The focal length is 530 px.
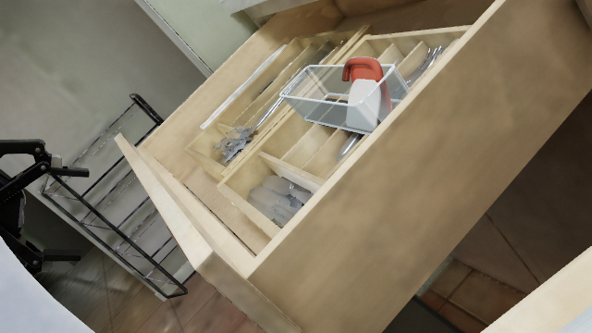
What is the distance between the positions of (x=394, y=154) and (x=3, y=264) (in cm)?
32.9

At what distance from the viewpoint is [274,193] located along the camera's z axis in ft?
2.277

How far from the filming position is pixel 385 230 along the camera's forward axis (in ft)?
1.447

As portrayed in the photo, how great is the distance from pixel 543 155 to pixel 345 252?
377mm

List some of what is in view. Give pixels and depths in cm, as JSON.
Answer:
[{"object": "metal utensil", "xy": [280, 186], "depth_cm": 68.3}]

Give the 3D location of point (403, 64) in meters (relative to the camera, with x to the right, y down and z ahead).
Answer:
(0.132, -0.126, 0.654)

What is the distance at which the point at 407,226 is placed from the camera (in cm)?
44.9

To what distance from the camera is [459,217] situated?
0.468m

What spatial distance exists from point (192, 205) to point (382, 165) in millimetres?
259

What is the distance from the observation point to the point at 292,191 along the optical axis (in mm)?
647

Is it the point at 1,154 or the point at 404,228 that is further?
the point at 1,154

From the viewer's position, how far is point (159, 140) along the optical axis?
1106 mm

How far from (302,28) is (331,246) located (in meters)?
0.845

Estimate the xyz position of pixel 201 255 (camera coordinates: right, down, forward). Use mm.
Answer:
(-66, 63, 373)

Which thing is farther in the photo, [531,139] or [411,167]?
[531,139]

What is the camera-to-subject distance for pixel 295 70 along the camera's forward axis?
100.8 centimetres

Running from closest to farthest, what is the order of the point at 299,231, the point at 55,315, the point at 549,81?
the point at 55,315
the point at 299,231
the point at 549,81

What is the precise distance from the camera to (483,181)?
472mm
